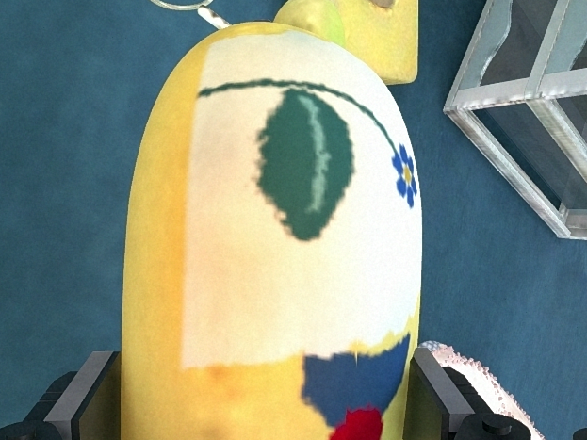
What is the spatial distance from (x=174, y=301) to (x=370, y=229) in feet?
0.140

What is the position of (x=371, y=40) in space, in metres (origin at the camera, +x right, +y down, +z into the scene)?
(0.041, -0.095, 0.309)

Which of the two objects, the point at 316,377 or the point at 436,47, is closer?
the point at 316,377

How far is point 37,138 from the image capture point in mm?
234

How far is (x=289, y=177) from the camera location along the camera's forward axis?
0.378 ft

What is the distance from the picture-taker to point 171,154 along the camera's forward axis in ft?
0.407

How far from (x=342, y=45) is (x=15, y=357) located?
0.573ft

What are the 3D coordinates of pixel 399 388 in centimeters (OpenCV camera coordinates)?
(2.4, 3.8, 13.3)

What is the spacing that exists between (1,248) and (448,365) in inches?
9.73

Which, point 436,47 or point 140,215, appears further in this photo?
point 436,47

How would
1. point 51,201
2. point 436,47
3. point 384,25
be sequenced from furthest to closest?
1. point 436,47
2. point 384,25
3. point 51,201

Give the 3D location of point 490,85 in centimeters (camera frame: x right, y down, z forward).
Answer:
(12.9, -8.8, 38.5)

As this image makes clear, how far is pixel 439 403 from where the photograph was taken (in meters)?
0.118

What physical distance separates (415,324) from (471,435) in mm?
41

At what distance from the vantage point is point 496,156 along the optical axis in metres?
0.435

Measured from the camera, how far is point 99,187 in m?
0.251

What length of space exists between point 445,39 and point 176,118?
32.1 centimetres

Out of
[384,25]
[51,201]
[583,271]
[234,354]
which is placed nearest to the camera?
[234,354]

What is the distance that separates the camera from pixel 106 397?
0.428 feet

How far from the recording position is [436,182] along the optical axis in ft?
1.333

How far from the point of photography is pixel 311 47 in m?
0.131

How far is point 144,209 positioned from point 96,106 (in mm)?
138

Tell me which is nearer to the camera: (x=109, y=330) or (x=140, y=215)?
(x=140, y=215)
